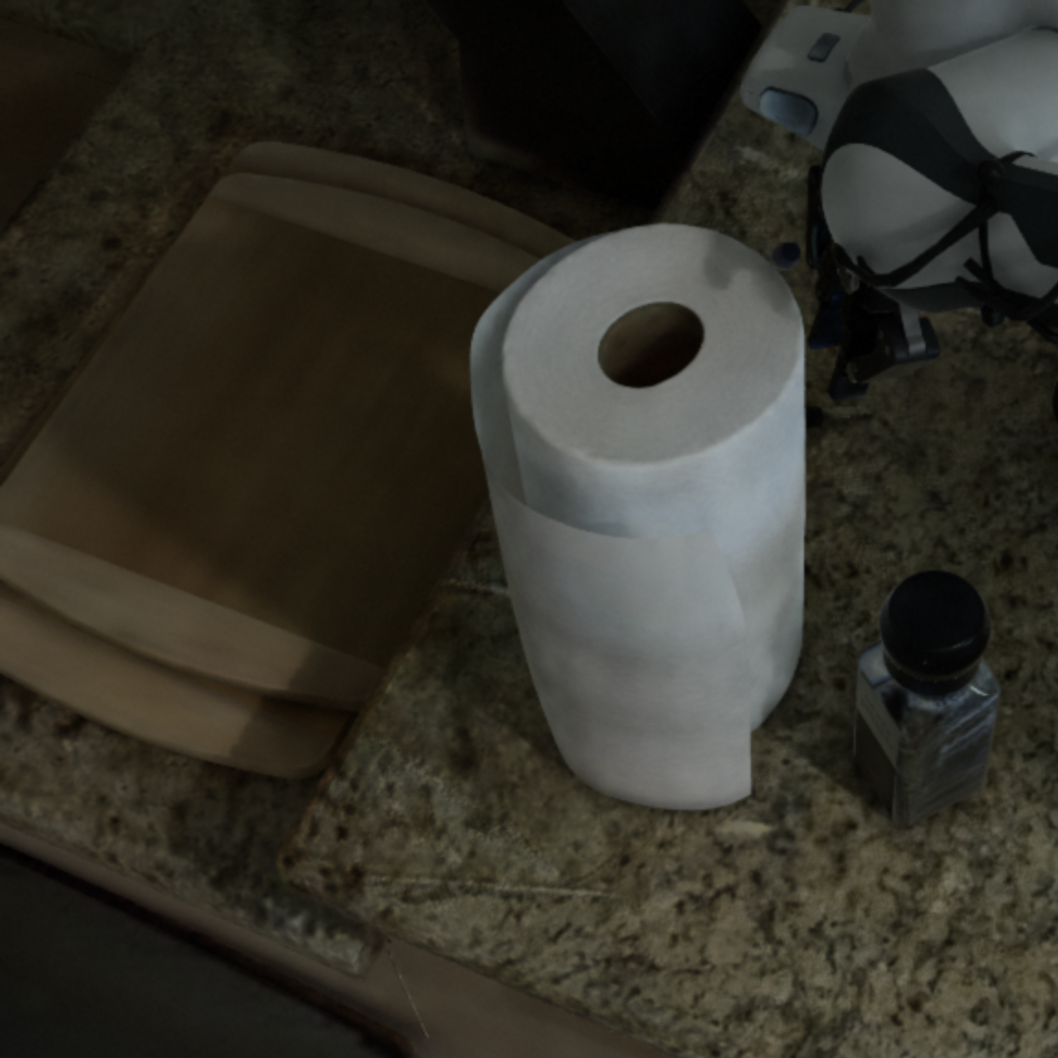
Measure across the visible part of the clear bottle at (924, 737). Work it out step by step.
Physical size ≈ 7.2 cm
Endpoints: (854, 726), (991, 749)
Size in pixels = √((991 − 854)² + (749 − 726)²) = 139 px
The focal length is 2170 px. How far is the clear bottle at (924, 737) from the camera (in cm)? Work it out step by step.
Distance from the camera = focal length × physical size / size in pixels = 2170 × 7.2 / 139 = 112.4 cm
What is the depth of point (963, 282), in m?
0.859
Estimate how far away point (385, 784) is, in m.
1.167
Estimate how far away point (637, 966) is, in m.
1.108
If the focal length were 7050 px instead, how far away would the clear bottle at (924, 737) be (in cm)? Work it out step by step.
Distance from the camera = focal length × physical size / size in pixels = 7050 × 7.2 / 139 = 365.2 cm
